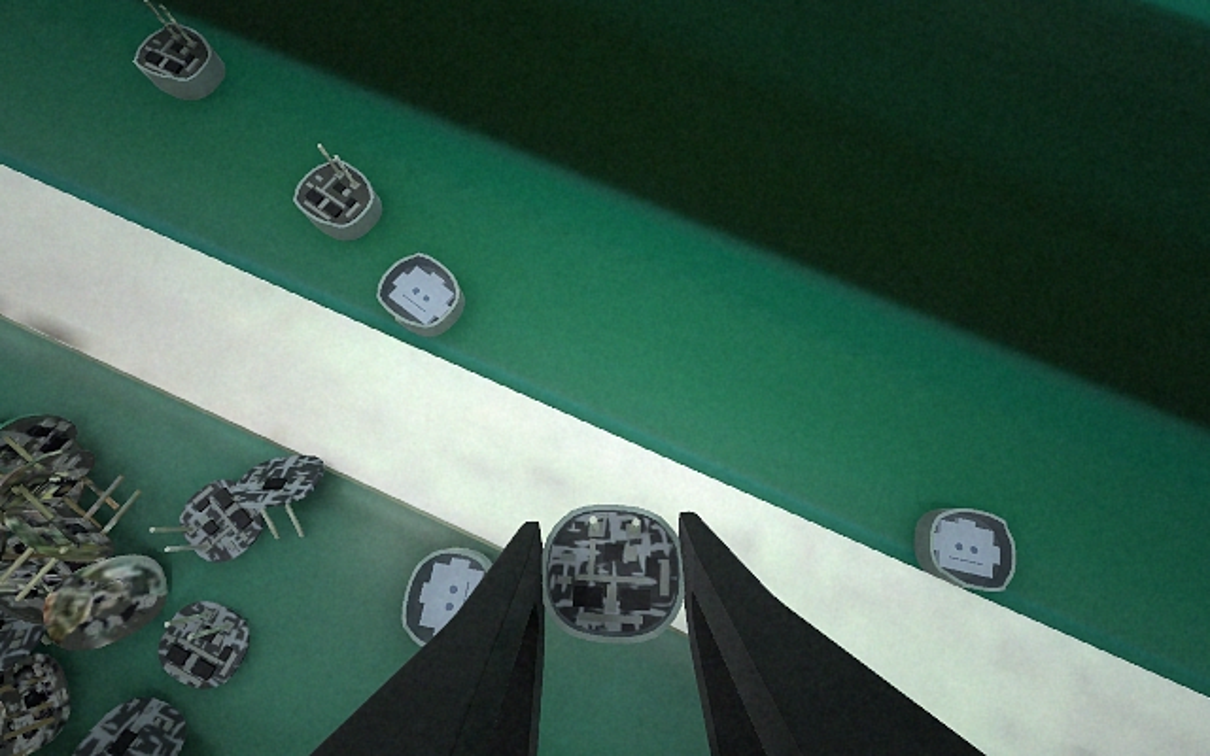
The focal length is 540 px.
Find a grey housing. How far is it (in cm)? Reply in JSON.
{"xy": [940, 532], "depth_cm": 18.2}
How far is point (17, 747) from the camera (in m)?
0.153
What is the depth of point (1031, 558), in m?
0.188
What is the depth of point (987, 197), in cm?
22.6
